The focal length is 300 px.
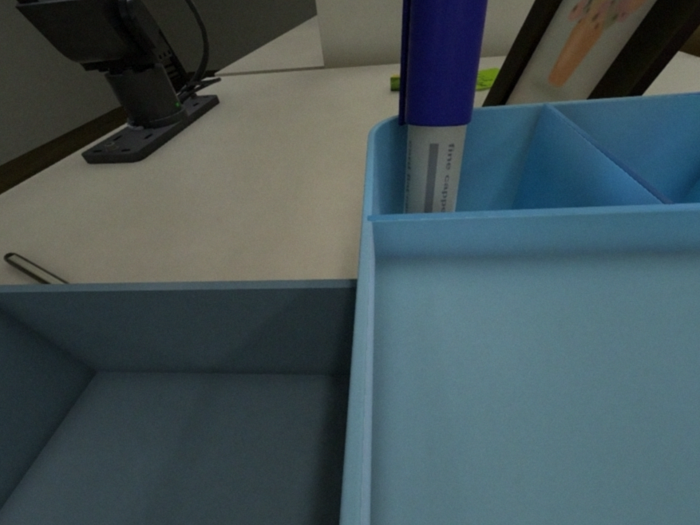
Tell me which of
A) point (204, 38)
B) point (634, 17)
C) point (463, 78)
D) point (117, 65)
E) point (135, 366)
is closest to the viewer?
point (463, 78)

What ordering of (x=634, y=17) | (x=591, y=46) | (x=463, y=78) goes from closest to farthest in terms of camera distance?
1. (x=463, y=78)
2. (x=634, y=17)
3. (x=591, y=46)

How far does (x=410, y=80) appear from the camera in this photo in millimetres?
64

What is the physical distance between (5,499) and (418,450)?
0.303 feet

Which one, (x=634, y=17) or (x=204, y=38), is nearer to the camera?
(x=634, y=17)

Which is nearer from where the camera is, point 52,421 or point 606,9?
point 52,421

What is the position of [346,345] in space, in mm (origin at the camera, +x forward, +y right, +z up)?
(68, -1, -18)

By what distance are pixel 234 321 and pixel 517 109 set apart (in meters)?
0.087

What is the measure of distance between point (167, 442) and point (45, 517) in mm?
23

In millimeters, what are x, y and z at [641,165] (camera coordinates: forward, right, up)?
(82, 85, 28)

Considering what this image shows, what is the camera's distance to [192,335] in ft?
0.227

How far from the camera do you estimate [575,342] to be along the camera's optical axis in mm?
38

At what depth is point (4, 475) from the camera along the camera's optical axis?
6.8 centimetres

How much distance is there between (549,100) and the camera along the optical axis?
204 mm

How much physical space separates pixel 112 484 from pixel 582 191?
11.7 cm

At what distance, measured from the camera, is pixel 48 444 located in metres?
0.076

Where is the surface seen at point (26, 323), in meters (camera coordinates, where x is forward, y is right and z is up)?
(0.070, -0.072, -0.013)

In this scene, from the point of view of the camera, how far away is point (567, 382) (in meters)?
0.035

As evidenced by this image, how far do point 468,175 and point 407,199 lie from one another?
0.026 m

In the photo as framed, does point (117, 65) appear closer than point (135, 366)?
No

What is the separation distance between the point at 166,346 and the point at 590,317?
8.4 cm

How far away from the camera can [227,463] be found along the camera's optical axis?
68 mm

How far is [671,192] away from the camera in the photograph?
0.288 ft
